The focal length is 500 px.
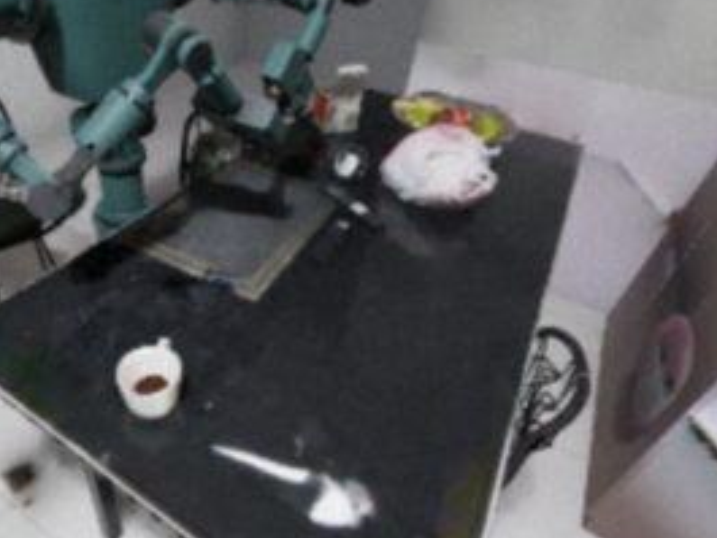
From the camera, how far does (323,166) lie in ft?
4.393

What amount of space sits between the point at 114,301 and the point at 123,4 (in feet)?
1.735

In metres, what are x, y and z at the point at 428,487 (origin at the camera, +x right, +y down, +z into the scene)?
(0.084, 0.283, 0.685)

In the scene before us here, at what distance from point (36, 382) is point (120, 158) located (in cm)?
54.8

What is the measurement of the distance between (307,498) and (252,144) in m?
0.620

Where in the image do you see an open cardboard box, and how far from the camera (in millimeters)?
[342, 104], 1478 millimeters

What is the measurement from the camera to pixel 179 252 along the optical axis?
943 millimetres

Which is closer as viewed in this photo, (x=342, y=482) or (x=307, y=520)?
(x=307, y=520)

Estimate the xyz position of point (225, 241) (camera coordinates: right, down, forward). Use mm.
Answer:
(-275, -56, 999)

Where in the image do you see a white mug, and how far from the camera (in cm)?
(139, 387), 67.8 cm

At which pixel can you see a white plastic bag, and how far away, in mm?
[420,163], 1198 mm

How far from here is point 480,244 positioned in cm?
116.9

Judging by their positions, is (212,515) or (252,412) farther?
(252,412)

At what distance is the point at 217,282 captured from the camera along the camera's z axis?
0.881 m

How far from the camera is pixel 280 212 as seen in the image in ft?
3.683

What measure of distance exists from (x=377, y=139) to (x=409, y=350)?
2.764ft

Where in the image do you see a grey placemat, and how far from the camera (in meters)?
[263,233], 1.046 meters

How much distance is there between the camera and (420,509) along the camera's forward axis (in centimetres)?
65.9

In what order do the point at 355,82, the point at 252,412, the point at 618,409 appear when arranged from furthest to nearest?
the point at 618,409 → the point at 355,82 → the point at 252,412

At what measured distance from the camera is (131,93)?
0.632 m

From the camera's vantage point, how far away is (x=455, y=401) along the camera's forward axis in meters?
0.808
